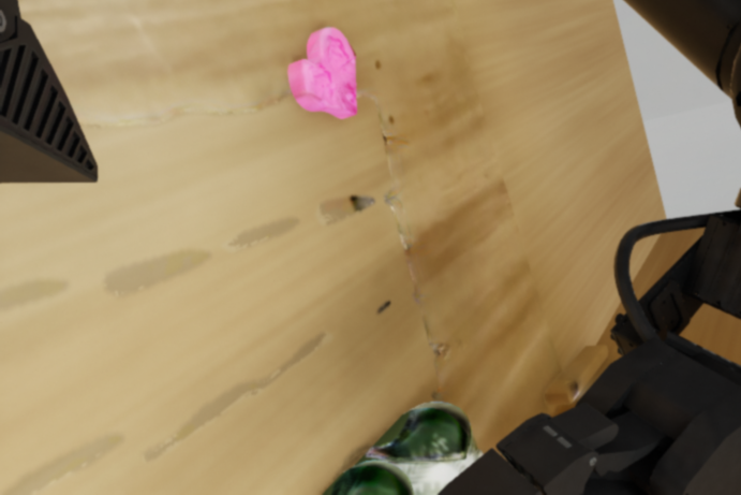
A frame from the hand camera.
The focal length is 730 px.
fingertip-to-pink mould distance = 296 millimeters
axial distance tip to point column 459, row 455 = 260 millimeters
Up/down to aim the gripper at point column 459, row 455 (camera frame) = down
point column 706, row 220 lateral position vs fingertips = right 240 millimeters
